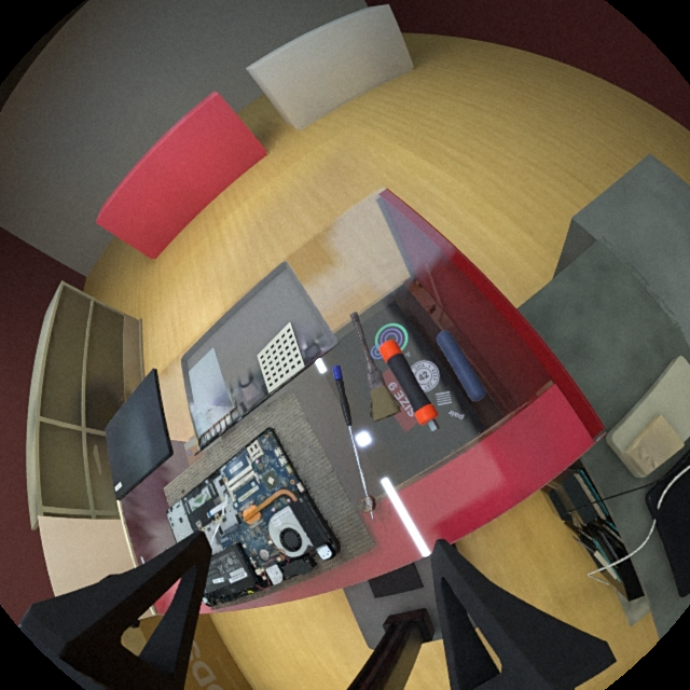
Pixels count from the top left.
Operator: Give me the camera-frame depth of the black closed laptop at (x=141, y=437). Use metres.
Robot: I'd estimate 0.602 m.
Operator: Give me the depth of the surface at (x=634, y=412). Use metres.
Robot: I'd estimate 0.393 m.
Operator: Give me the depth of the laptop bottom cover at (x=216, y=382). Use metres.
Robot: I'd estimate 0.581 m.
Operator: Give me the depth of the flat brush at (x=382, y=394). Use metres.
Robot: I'd estimate 0.423 m.
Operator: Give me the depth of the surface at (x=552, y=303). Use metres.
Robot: I'd estimate 0.578 m.
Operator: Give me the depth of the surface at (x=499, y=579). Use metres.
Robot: I'd estimate 0.841 m.
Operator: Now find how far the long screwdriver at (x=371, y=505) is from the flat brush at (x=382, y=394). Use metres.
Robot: Estimated: 0.161 m.
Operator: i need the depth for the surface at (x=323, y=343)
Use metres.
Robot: The depth is 0.502 m.
